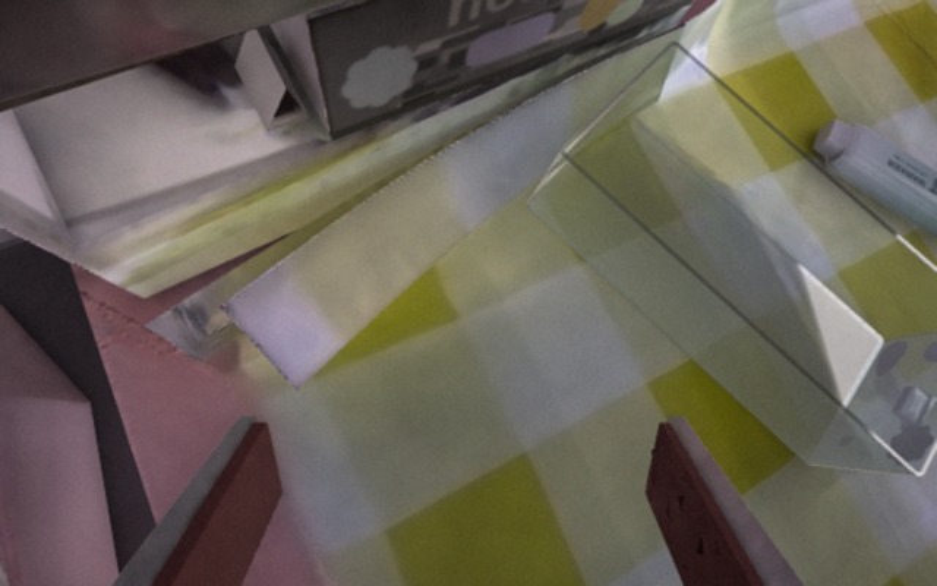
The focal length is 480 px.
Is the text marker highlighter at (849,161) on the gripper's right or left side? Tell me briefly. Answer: Right, I think.
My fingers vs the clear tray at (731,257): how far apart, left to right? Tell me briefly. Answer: Close to 4.5 in to the right.
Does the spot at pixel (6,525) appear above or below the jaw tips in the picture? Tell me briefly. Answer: The spot at pixel (6,525) appears below the jaw tips in the picture.
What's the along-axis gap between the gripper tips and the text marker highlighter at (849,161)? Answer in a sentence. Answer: I'd say 5.5 in.
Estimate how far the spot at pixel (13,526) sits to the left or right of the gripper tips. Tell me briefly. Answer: Should be 7.1 in to the left.
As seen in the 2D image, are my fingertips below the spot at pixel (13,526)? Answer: No.
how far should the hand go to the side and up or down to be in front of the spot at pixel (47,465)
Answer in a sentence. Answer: Shift 7.6 in to the left and 3.4 in down.
